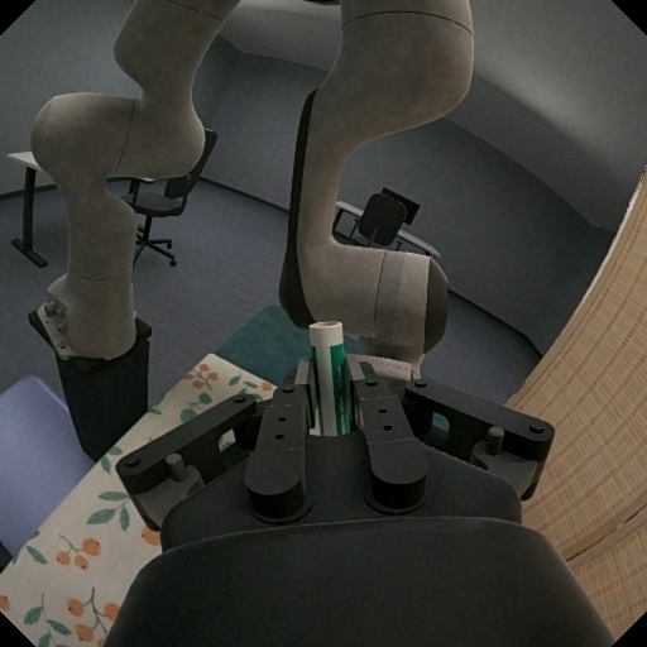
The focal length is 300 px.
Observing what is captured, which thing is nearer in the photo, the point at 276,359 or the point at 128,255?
the point at 128,255

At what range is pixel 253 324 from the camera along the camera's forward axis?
687 millimetres

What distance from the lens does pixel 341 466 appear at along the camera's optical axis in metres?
0.068

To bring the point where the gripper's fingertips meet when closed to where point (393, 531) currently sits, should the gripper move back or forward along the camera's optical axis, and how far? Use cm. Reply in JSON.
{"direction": "back", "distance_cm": 12.9}

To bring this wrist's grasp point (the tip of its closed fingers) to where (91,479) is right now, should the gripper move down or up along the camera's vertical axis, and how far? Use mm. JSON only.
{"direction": "down", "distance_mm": 163}

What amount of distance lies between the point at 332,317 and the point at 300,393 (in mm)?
187

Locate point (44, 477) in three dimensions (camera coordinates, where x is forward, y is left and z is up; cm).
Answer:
(43.2, 68.6, -37.8)

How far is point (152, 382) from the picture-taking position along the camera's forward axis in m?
1.241

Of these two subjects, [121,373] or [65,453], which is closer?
[121,373]

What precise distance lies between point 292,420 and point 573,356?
812 mm

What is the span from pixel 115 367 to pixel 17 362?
120.1cm

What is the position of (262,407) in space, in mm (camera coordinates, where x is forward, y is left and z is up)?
(111, 24, -33)

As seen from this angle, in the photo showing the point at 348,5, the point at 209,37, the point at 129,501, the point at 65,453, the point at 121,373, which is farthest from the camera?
the point at 65,453

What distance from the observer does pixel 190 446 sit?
7.9cm

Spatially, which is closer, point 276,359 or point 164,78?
point 164,78

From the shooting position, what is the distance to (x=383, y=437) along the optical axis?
0.069 m

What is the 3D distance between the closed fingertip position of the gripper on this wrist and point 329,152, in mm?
180

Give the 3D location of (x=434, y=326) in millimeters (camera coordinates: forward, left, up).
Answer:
(272, -106, -3)

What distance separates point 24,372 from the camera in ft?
2.839

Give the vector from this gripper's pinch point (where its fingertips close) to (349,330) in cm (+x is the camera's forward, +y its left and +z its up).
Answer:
(15.1, -2.3, 2.1)

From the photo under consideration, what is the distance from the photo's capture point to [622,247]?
1.533 feet

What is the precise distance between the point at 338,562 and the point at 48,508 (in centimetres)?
84.1

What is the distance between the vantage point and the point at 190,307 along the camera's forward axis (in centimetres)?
185.2

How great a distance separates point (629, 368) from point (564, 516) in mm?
349

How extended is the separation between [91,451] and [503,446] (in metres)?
0.816

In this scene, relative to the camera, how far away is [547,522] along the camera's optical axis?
0.429 meters

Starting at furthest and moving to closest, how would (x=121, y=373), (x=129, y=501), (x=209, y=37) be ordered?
(x=121, y=373)
(x=129, y=501)
(x=209, y=37)
